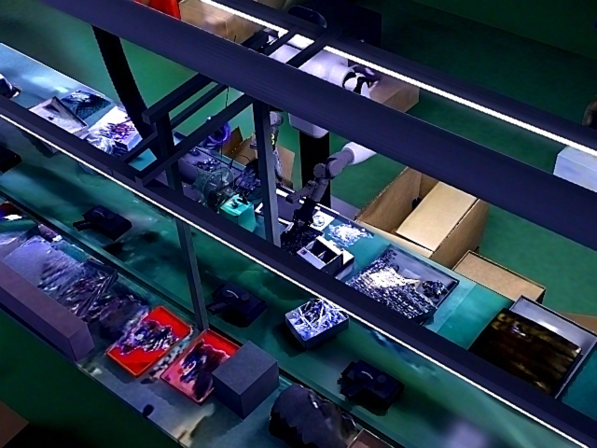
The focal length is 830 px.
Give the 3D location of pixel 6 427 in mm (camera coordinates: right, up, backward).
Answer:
(-1125, -784, -3177)

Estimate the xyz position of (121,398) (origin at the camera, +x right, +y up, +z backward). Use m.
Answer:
(-0.611, -0.602, -2.856)

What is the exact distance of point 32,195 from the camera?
361.9 cm

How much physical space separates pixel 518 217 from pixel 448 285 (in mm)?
1440

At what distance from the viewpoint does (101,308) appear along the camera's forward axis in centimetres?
314.5

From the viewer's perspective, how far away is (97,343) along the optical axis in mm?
3026

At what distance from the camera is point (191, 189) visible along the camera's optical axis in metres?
3.59

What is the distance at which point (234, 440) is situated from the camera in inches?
107.14

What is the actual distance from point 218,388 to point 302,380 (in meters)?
0.30

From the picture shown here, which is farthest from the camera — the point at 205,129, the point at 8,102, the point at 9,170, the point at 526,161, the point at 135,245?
the point at 526,161

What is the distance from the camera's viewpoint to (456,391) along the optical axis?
281.8cm

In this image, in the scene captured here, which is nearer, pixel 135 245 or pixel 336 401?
pixel 336 401

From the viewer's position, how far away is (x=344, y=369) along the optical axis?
2.90m

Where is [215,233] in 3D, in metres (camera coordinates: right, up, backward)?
(-0.231, -0.027, -2.286)

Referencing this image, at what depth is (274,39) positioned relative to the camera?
337.3 centimetres

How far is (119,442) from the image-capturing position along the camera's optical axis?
11.674ft

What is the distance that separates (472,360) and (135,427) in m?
2.11

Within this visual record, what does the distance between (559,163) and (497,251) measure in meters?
0.57

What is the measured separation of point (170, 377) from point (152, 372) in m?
0.08

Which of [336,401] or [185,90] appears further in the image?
[336,401]

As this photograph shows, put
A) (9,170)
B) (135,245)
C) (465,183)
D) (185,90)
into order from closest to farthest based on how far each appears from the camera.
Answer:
(465,183), (185,90), (135,245), (9,170)

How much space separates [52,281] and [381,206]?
4.640 feet

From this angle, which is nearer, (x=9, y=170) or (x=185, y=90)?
(x=185, y=90)
